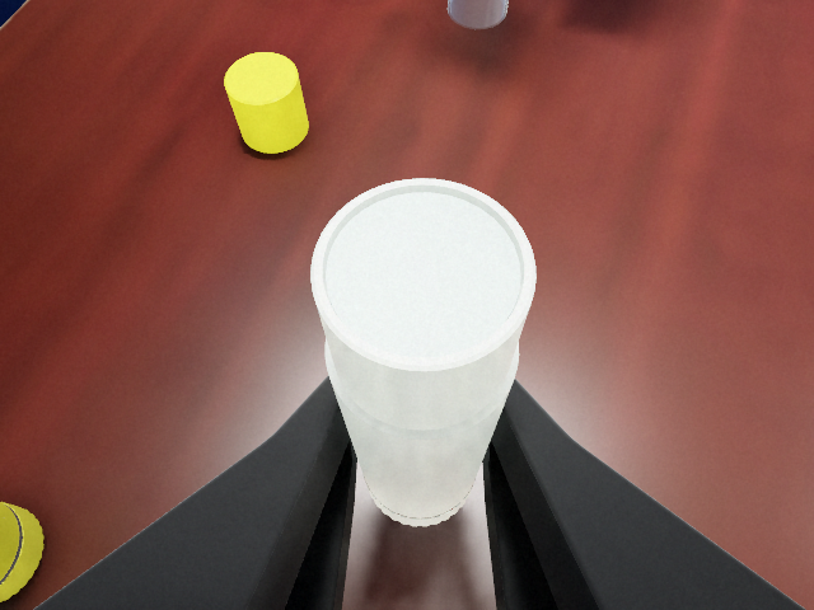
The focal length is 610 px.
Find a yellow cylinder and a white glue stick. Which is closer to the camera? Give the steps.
Yellow cylinder: pixel (265, 88), depth: about 20.5 cm
White glue stick: pixel (441, 262), depth: about 6.2 cm
Depths: 6.2 < 20.5
Closer: white glue stick
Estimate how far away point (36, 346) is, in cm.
18.9
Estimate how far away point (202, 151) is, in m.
0.22
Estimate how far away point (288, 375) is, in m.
0.18
